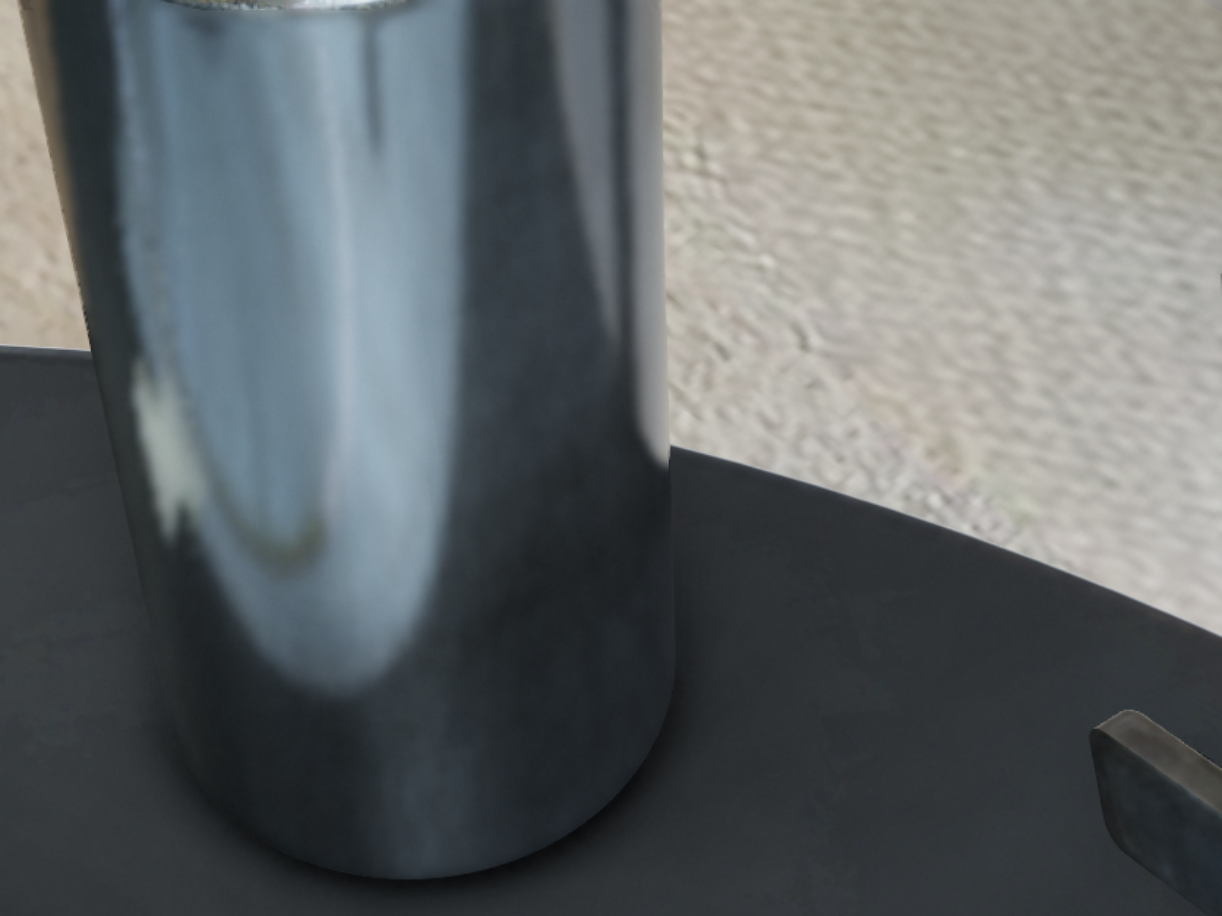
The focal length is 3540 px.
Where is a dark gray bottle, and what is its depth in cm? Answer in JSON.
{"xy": [470, 441], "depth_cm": 48.5}
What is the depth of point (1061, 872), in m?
0.562
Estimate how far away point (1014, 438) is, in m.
1.572
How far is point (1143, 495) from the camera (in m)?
1.547
